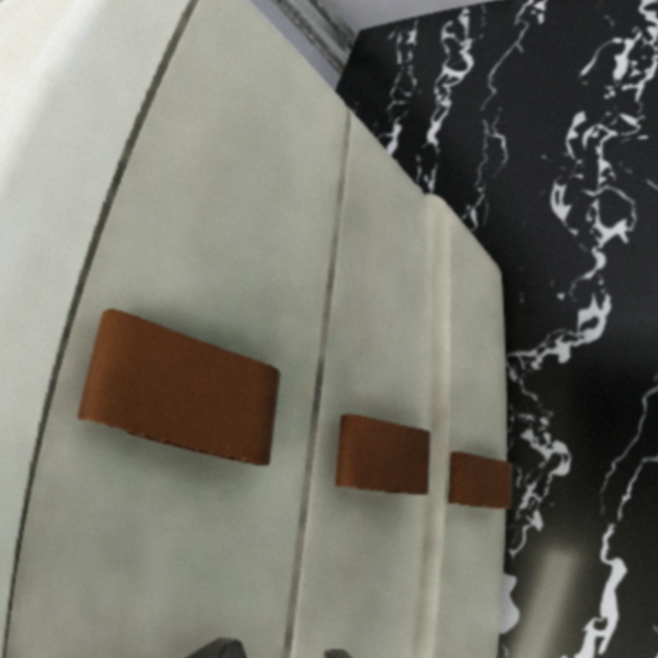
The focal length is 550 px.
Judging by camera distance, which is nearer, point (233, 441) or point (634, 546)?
point (233, 441)

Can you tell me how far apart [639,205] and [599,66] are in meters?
0.112

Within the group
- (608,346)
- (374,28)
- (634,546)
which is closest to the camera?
(634,546)

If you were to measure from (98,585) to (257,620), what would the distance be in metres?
0.047

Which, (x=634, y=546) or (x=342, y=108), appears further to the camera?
(x=634, y=546)

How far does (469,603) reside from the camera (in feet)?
0.680

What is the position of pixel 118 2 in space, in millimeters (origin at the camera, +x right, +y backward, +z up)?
(-50, -106, 75)

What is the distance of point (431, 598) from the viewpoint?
18.6cm

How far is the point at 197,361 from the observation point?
106mm

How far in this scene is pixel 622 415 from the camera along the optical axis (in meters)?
0.237

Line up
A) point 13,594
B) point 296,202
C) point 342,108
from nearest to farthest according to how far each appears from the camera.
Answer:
point 13,594, point 296,202, point 342,108

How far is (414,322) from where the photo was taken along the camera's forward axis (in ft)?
0.697

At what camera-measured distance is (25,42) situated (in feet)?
0.557

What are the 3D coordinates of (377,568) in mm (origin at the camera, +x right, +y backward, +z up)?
(16, -167, -78)

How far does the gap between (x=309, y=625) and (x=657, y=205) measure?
0.263m

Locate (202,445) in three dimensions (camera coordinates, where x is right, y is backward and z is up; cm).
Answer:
(-2.4, -10.2, -2.3)

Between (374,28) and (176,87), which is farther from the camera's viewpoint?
(374,28)

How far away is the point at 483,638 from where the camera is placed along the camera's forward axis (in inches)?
8.48

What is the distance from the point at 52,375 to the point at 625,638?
0.251 metres

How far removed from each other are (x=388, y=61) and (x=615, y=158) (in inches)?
8.98

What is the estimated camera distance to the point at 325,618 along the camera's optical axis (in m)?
0.142

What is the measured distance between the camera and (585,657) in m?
0.205

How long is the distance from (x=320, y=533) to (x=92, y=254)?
0.312ft
